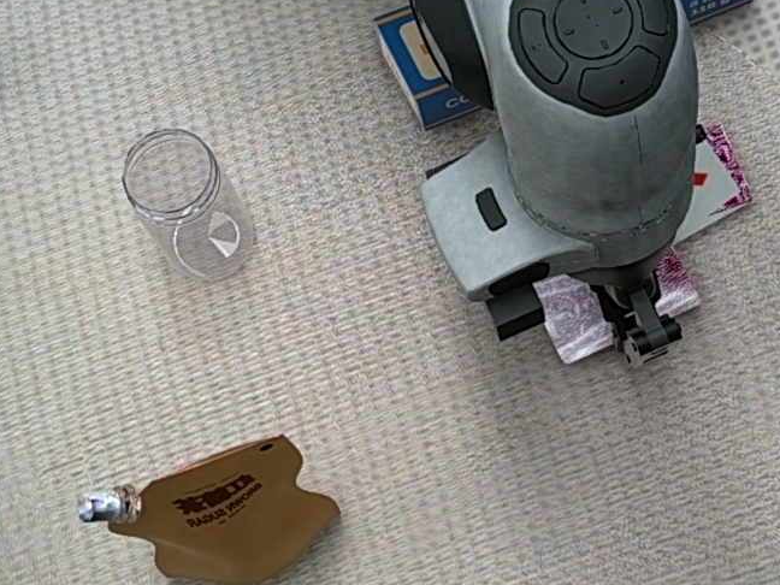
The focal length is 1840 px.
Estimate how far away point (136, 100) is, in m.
1.155
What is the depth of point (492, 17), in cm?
76.8
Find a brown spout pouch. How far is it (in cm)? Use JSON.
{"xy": [199, 529], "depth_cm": 93.6}
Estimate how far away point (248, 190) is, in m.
1.127
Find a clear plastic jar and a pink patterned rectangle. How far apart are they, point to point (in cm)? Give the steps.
Clear plastic jar: pixel (208, 213), depth ~ 103.0 cm
Pink patterned rectangle: pixel (722, 149), depth ~ 109.7 cm
Gap across the image ~ 30.2 cm
Depth gap = 109.7 - 103.0 = 6.7 cm
Total distance = sqrt(gap across the image**2 + depth gap**2) = sqrt(30.2**2 + 6.7**2) = 30.9 cm
